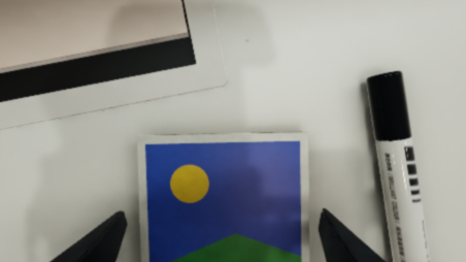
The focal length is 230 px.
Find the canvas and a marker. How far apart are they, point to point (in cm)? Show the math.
Canvas: pixel (256, 230), depth ≈ 10.7 cm
Marker: pixel (391, 157), depth ≈ 10.4 cm
Gap in the image plane ≈ 7.1 cm
Depth gap = 10.7 - 10.4 = 0.3 cm
Distance = √(gap in the image plane² + depth gap²) = √(7.1² + 0.3²) = 7.1 cm
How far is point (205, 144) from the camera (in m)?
0.105
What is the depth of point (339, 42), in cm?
11.5
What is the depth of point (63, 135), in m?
0.115
